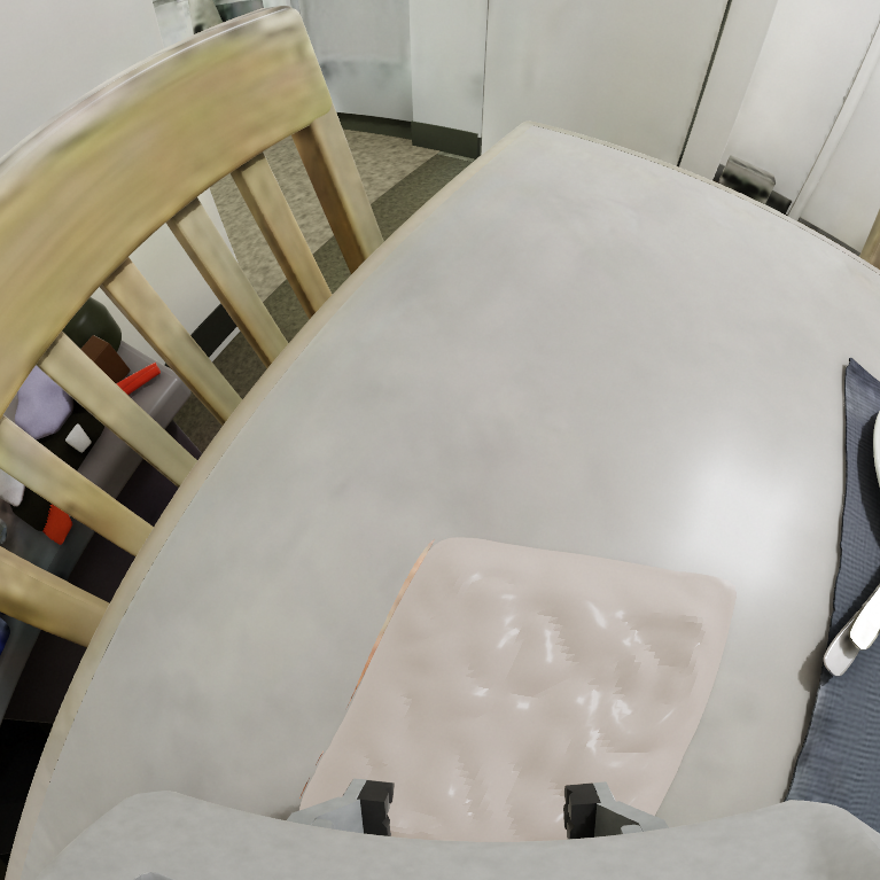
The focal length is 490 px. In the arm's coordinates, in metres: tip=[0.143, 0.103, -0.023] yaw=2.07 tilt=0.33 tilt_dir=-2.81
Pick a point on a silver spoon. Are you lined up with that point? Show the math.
Silver spoon: pixel (866, 623)
Going straight down, the gripper lands at: (479, 795)
Offset right in the image ≈ 0.175 m
Offset up in the image ≈ 0.053 m
Image right, in the arm's axes = (cos(yaw), sin(yaw)) = (cos(2.07), sin(2.07)) = (-0.479, 0.878)
Image up, in the arm's axes = (-sin(yaw), cos(yaw)) = (-0.878, -0.479)
Move = offset right × image right + offset up × image up = 0.175 × (-0.479, 0.878) + 0.053 × (-0.878, -0.479) = (-0.130, 0.128) m
Target = tip + move = (0.143, 0.103) + (-0.130, 0.128) = (0.013, 0.231) m
Length of the move = √((-0.130)² + 0.128²) = 0.182 m
Lined up (within 0.02 m)? 0.182 ≥ 0.02, so no
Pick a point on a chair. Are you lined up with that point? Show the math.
Chair: pixel (256, 69)
Going straight down, the gripper lands at: (479, 795)
Offset right in the image ≈ -0.160 m
Offset up in the image ≈ 0.380 m
Image right, in the arm's axes = (cos(yaw), sin(yaw)) = (cos(2.07), sin(2.07)) = (-0.479, 0.878)
Image up, in the arm's axes = (-sin(yaw), cos(yaw)) = (-0.878, -0.479)
Move = offset right × image right + offset up × image up = -0.160 × (-0.479, 0.878) + 0.380 × (-0.878, -0.479) = (-0.257, -0.323) m
Target = tip + move = (0.143, 0.103) + (-0.257, -0.323) = (-0.114, -0.220) m
Length of the move = √((-0.257)² + (-0.323)²) = 0.413 m
Lined up (within 0.02 m)? 0.413 ≥ 0.02, so no
